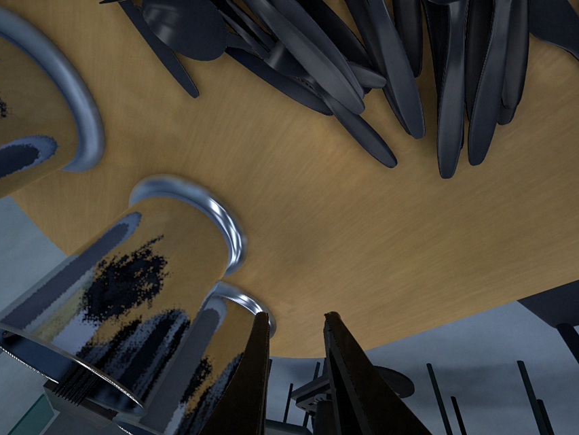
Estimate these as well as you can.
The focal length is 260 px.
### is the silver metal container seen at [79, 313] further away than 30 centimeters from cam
no

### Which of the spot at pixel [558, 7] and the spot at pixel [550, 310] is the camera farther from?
spot at pixel [550, 310]

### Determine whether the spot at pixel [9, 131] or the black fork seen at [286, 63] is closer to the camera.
black fork seen at [286, 63]

